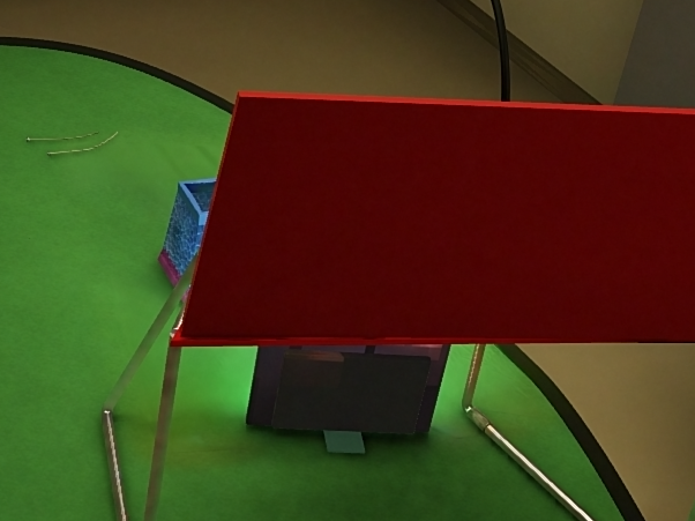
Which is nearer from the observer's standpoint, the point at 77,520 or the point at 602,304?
the point at 602,304

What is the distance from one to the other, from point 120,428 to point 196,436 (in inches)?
4.20

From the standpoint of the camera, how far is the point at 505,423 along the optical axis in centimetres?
262.5

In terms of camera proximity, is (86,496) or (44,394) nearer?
(86,496)

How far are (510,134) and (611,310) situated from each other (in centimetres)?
34.9

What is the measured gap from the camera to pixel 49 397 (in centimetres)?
249.9

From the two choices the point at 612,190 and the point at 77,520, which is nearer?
the point at 612,190

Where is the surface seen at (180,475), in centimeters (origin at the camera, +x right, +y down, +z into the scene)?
(-22.7, 29.2, 241.4)

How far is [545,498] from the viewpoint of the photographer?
98.57 inches

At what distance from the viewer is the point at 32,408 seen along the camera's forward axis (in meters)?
2.475

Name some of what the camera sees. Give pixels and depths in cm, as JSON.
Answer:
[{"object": "red furniture", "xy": [679, 200], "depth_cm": 187.1}]

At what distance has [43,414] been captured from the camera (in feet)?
8.100

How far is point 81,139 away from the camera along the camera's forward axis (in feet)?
10.087

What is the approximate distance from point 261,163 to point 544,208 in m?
0.315

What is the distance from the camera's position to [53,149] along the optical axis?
3.032 m

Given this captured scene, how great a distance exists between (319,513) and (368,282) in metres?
0.596

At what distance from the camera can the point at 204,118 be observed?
3.202 metres

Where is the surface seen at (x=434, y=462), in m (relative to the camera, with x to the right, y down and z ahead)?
(0.124, 0.287, 2.526)
